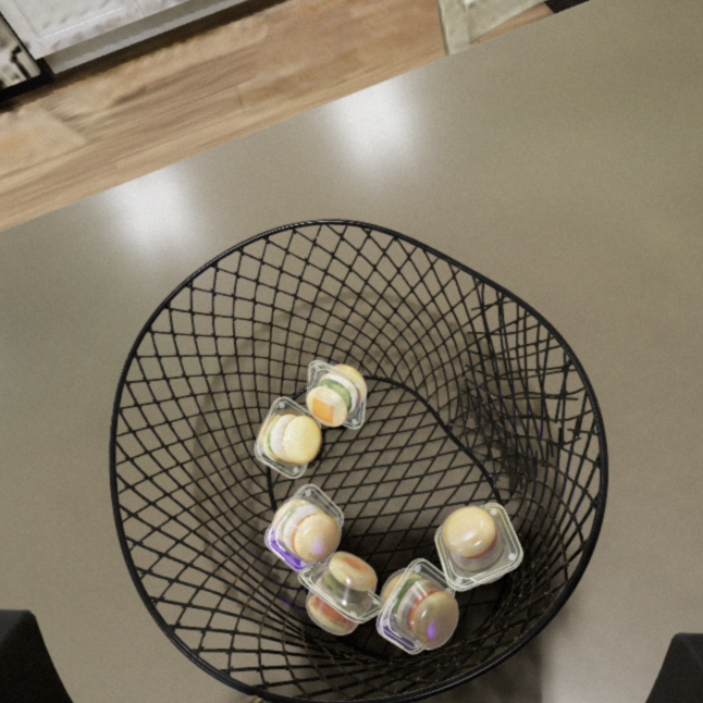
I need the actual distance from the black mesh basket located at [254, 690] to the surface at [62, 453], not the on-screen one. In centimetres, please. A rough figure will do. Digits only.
24
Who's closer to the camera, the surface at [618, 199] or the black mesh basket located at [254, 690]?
black mesh basket located at [254, 690]
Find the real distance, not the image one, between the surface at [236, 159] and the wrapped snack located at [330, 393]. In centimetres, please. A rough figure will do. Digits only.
25
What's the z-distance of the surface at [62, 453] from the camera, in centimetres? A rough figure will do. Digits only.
38
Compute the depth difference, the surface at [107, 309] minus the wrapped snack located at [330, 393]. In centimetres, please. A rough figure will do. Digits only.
11
